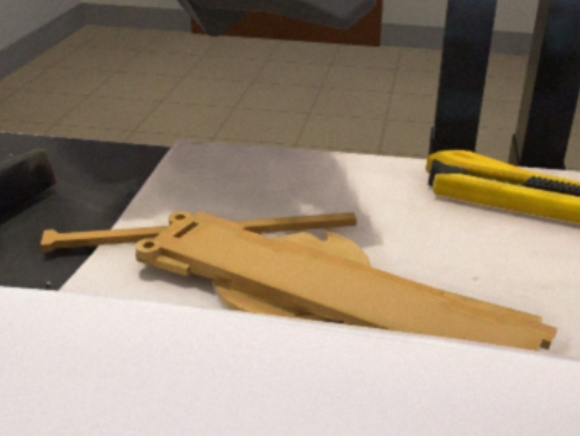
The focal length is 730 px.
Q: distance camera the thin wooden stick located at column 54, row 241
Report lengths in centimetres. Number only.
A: 26.3
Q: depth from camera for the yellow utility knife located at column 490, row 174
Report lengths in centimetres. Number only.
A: 29.7
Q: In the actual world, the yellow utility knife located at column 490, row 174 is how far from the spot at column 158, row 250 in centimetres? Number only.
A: 13.8
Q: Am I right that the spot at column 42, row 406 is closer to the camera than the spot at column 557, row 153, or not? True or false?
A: true
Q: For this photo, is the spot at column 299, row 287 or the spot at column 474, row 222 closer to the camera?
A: spot at column 299, row 287
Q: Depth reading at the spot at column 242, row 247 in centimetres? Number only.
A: 24.7
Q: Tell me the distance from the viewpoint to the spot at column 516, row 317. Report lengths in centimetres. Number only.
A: 21.3
